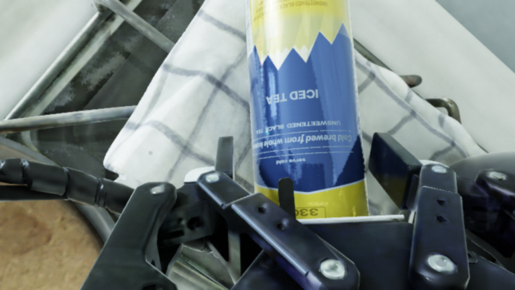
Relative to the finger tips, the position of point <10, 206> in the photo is lower.
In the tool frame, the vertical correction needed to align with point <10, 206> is 4 cm down.
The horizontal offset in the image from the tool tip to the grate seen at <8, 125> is 16 cm left.
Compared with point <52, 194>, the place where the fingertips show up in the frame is higher.
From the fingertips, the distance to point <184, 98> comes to 7 cm.
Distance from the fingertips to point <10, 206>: 17 cm.
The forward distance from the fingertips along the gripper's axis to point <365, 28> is 13 cm.
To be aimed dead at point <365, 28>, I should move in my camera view up.
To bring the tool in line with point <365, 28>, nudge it right.
